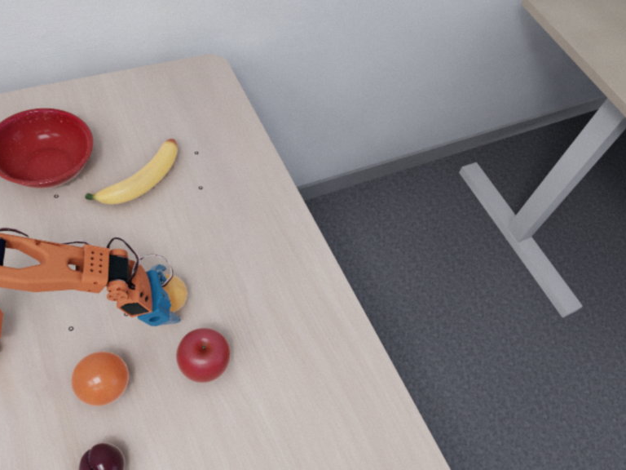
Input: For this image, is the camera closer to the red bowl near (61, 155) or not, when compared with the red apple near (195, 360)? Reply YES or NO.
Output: NO
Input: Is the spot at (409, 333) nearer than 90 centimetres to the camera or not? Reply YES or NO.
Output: NO
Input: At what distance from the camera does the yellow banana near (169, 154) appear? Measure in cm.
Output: about 100.0 centimetres
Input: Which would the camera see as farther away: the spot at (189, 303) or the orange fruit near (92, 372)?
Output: the spot at (189, 303)
